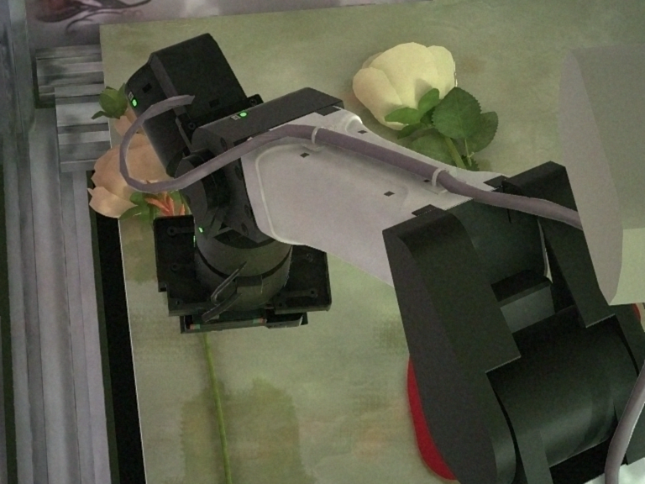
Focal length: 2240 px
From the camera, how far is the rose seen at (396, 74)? Around 5.1ft.
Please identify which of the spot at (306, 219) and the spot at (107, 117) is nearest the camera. The spot at (306, 219).
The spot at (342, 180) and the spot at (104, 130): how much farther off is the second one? Around 1.8ft.
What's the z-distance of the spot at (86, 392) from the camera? Around 4.9ft.
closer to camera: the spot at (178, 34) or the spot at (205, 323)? The spot at (205, 323).
